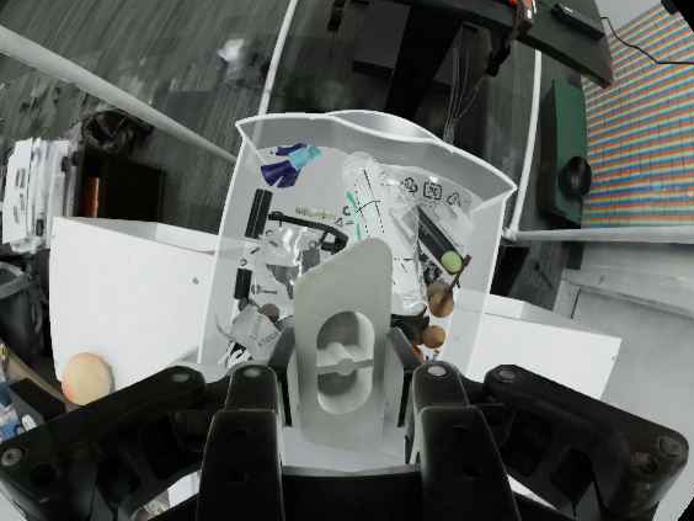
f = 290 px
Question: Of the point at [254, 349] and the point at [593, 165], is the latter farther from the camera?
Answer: yep

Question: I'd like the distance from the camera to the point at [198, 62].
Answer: 40.7 inches

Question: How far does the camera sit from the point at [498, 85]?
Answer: 40.6 inches

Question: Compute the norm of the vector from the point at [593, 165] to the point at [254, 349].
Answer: 51.9 inches

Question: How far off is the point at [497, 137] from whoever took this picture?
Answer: 41.4 inches

